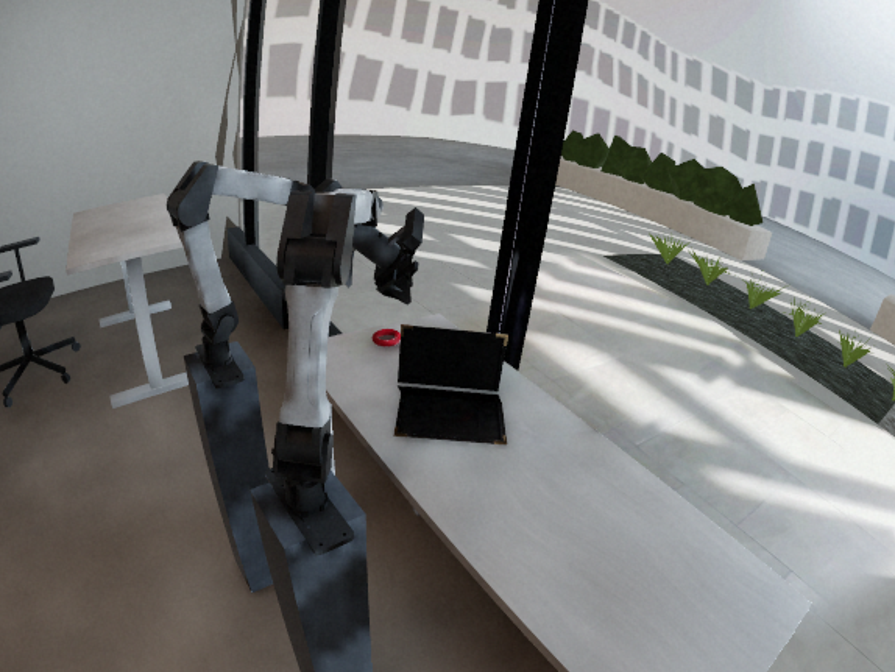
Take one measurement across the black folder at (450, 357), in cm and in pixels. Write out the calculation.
Real size ~ 22.2 cm
Opposite edges: (399, 353), (503, 362)
Apparent size = sqrt((503 - 399)**2 + (362 - 353)**2) = 104 px
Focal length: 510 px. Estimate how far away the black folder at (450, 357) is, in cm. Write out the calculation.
Depth = focal length * real size / apparent size = 510 * 22.2 / 104 = 108.9 cm
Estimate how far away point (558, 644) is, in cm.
65.5
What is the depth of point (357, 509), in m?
0.772
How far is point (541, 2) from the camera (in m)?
0.845
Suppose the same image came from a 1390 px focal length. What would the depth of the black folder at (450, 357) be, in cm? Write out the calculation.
Depth = focal length * real size / apparent size = 1390 * 22.2 / 104 = 296.7 cm
